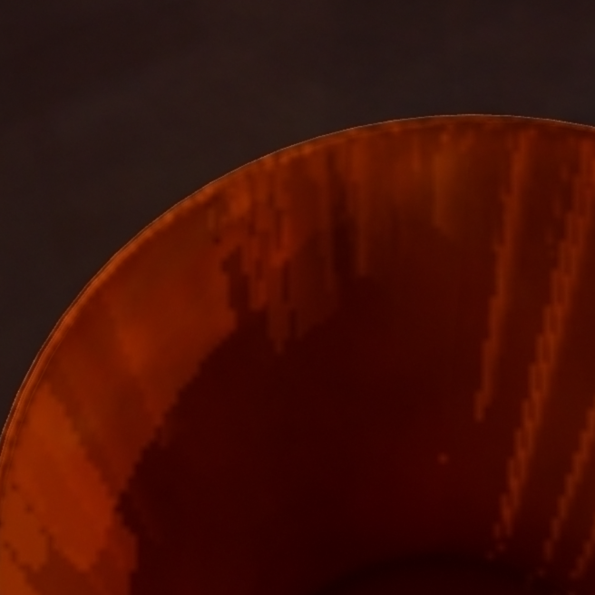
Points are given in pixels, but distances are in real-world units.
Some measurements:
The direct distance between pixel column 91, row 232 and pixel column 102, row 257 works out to 7mm.
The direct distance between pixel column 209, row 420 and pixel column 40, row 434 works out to 31mm.
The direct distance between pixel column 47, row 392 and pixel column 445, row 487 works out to 75mm.
